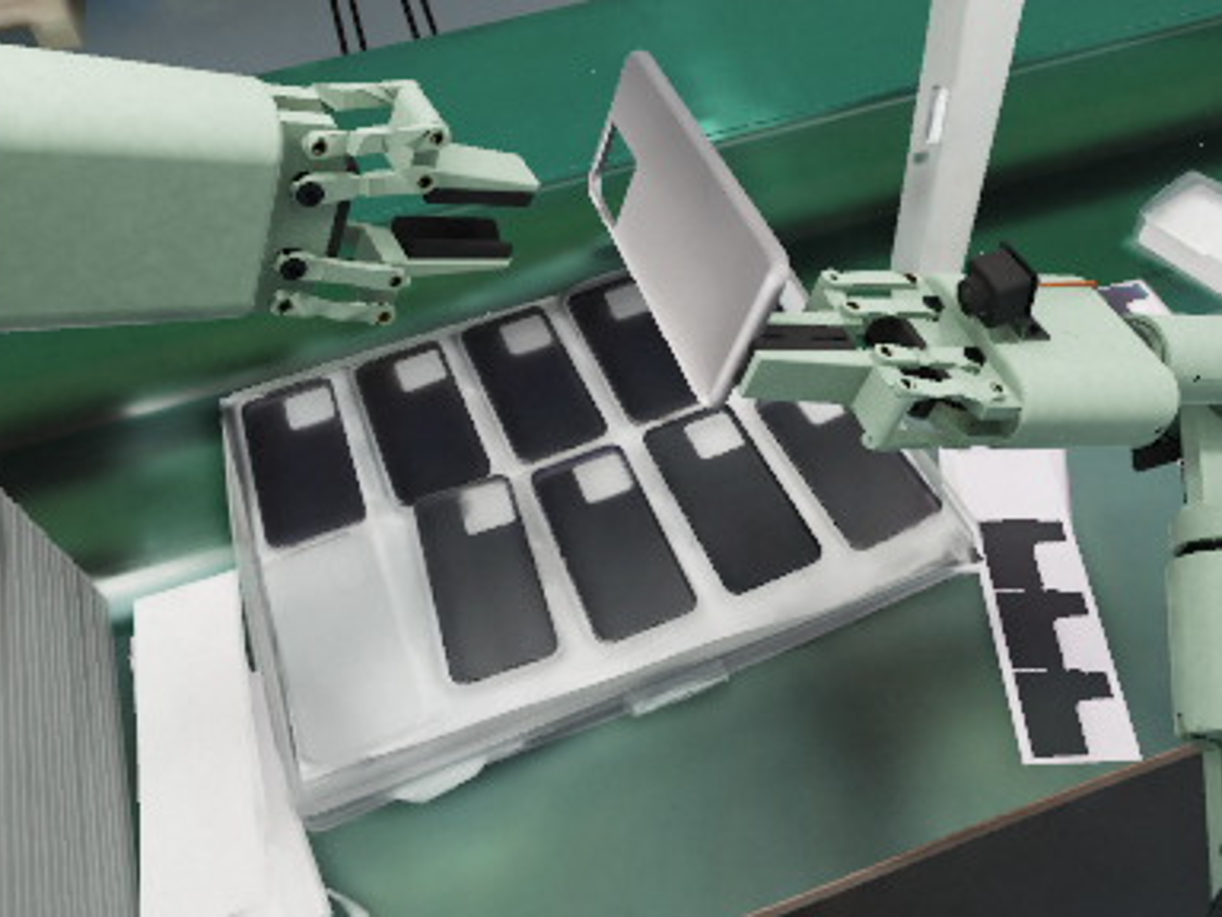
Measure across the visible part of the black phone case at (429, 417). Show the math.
Real size ≈ 8.1 cm
Opposite edges: (376, 438), (466, 404)
Apparent size = √((466 − 376)² + (438 − 404)²) = 96 px
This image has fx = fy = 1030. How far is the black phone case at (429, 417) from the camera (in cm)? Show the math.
Distance from the camera = focal length × real size ÷ apparent size = 1030 × 8.1 ÷ 96 = 86.9 cm
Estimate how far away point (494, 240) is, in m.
0.471
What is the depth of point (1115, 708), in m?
0.741
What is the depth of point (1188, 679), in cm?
53.1
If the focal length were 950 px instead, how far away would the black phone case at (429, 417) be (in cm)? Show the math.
Distance from the camera = focal length × real size ÷ apparent size = 950 × 8.1 ÷ 96 = 80.2 cm
